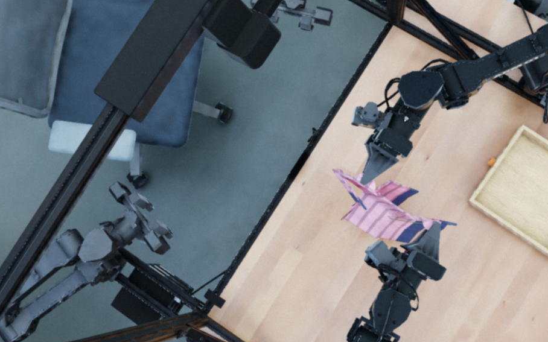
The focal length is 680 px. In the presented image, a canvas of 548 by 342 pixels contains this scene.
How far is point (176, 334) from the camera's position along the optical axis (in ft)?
4.48

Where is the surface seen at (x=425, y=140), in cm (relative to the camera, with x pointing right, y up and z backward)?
(36.5, 7.3, -163.4)

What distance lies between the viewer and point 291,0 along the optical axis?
4.932ft

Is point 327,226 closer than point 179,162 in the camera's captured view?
Yes

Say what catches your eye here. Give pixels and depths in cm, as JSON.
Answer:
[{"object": "trousers", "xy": [375, 212], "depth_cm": 146.0}, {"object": "box", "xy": [528, 163], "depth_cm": 159.2}]

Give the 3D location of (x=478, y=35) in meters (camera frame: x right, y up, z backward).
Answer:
(0.492, 0.325, -1.631)

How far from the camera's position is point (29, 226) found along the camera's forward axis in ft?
1.93

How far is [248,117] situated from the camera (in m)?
2.65

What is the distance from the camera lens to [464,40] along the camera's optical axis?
1.66 m

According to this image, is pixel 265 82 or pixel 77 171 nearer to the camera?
pixel 77 171

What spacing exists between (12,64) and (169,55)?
1.60 meters

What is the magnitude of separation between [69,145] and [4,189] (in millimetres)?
918

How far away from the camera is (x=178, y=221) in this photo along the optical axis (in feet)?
8.63

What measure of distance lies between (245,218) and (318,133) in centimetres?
99.1

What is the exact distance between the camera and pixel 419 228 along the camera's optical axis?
4.780 ft

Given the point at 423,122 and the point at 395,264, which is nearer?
the point at 395,264

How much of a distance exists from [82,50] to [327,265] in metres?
1.19

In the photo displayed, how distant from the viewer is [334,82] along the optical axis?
2624 mm
